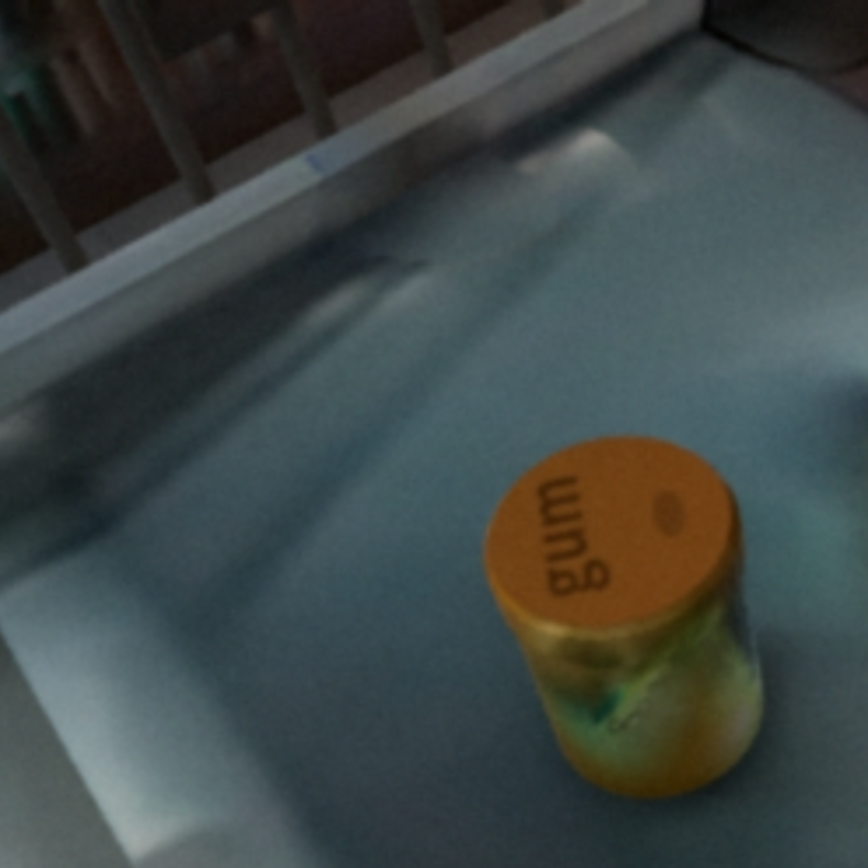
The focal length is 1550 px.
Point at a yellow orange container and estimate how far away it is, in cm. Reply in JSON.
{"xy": [663, 740], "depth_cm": 41.1}
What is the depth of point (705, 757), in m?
0.424
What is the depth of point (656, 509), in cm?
39.1
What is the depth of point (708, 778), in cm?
43.2
